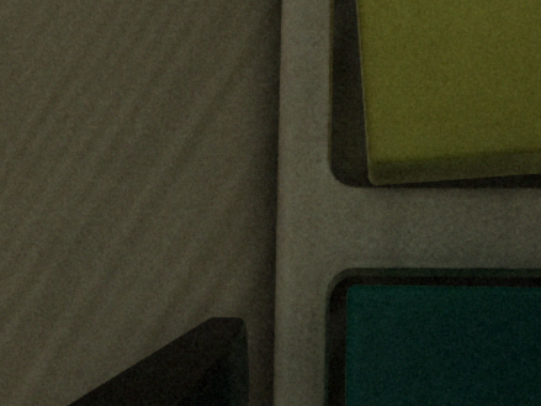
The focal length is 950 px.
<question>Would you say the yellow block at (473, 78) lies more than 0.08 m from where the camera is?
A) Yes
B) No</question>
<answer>A</answer>
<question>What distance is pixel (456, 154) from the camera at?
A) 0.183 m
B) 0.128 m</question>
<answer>B</answer>
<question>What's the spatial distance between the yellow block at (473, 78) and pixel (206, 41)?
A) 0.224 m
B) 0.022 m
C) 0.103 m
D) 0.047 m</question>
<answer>D</answer>
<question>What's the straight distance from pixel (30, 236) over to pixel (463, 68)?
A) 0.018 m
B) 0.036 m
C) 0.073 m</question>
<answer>C</answer>
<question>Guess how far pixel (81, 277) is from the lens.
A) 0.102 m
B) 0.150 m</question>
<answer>B</answer>
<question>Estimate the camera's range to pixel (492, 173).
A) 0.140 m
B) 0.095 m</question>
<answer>A</answer>
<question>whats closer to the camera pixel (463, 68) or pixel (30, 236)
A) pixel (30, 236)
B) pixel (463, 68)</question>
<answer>B</answer>
